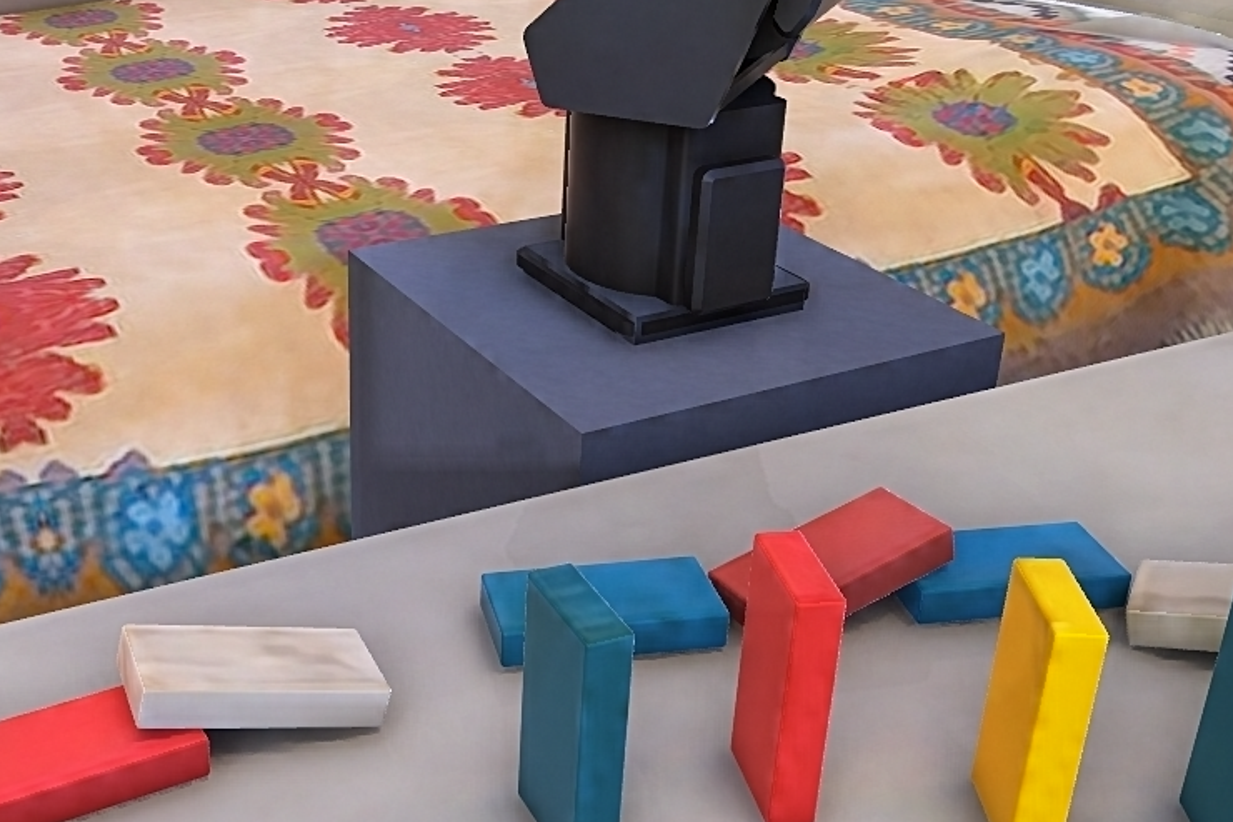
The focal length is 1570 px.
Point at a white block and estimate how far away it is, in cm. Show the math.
Location: (334, 677)
Opposite edges: (122, 676), (382, 676)
Size in pixels = 382 - 122 = 260 px
Real size ≈ 4.5 cm
Depth = focal length × real size / size in pixels = 1570 × 4.5 / 260 = 27.2 cm
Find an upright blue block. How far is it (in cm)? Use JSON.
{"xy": [575, 812], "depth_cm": 23.9}
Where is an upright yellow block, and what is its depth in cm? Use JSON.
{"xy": [1012, 734], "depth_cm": 24.6}
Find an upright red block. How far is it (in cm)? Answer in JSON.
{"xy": [807, 614], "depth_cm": 23.6}
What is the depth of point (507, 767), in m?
0.27
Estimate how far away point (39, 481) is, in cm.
57.2
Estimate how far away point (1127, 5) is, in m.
1.17
